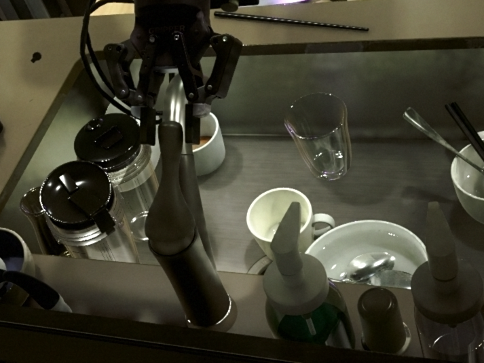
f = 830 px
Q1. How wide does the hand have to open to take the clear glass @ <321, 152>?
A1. 7.9 centimetres.

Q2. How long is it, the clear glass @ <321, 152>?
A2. 13.0 centimetres.

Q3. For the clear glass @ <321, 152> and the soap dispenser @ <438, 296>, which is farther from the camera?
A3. The clear glass.

